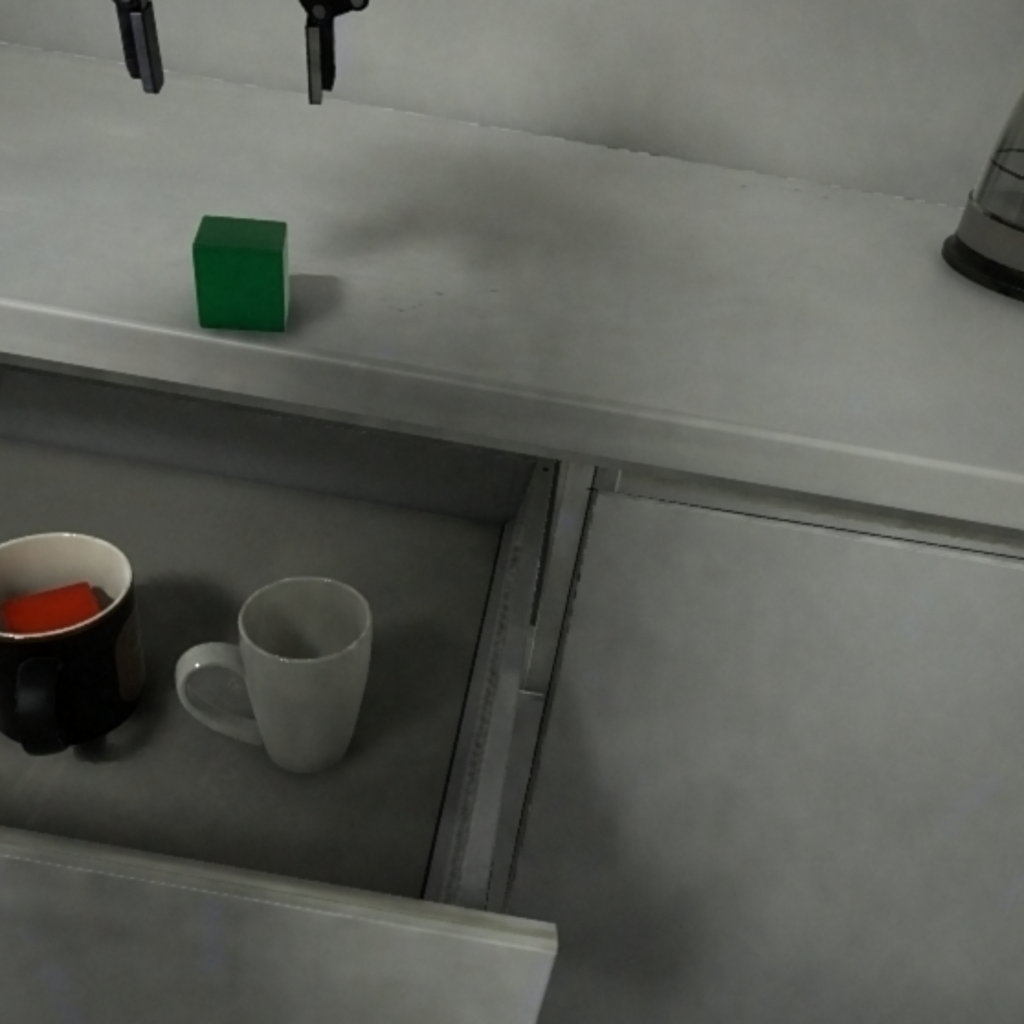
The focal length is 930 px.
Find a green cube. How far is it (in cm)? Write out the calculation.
Location: (254, 257)
Edges: (241, 218), (241, 330)
Span in the image = 330 - 218 = 112 px
Actual span ≈ 6.7 cm
Depth = focal length × actual span / span in the image = 930 × 6.7 / 112 = 55.6 cm
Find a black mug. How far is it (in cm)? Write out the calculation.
Location: (76, 674)
Edges: (25, 537), (92, 739)
Span in the image = √((92 - 25)² + (739 - 537)²) = 213 px
Actual span ≈ 12.4 cm
Depth = focal length × actual span / span in the image = 930 × 12.4 / 213 = 54.1 cm
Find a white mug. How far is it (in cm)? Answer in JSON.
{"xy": [296, 665], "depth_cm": 47.6}
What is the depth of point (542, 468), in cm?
71.8
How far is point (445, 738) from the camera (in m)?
0.581
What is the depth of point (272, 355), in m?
0.540
